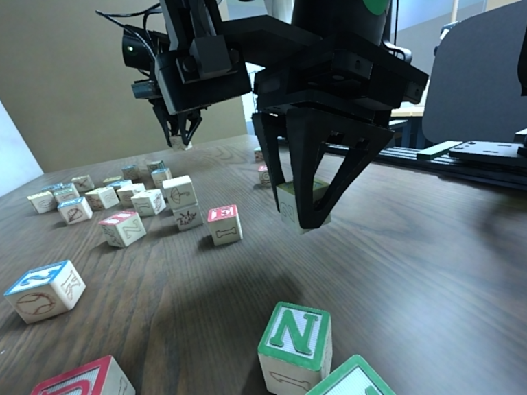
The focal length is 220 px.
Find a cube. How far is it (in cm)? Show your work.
Pixel: (289, 204)
Endpoints: (280, 184), (301, 234)
Apparent size = sqrt((301 - 280)^2 + (234 - 184)^2) = 54 px
True size: about 4.0 cm
Distance = focal length * true size / apparent size = 220 * 4.0 / 54 = 16.3 cm
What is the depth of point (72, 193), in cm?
40.9
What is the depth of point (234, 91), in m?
0.111
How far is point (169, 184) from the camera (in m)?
0.256
